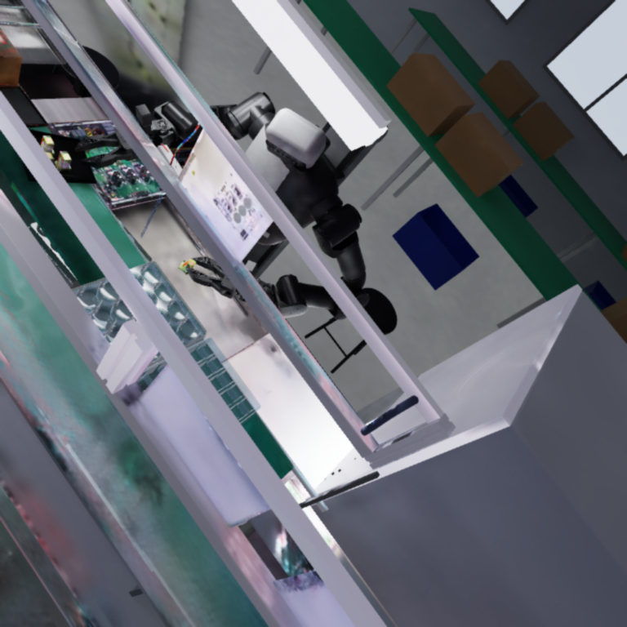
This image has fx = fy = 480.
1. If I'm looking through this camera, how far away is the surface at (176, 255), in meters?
1.90 m.
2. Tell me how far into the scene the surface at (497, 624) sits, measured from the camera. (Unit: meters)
1.17 m.
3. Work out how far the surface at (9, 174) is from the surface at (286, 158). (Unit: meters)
0.77 m.
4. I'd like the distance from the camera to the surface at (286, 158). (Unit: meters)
1.34 m.
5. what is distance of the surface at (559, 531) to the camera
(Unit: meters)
0.98 m.
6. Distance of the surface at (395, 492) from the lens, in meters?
1.21 m.
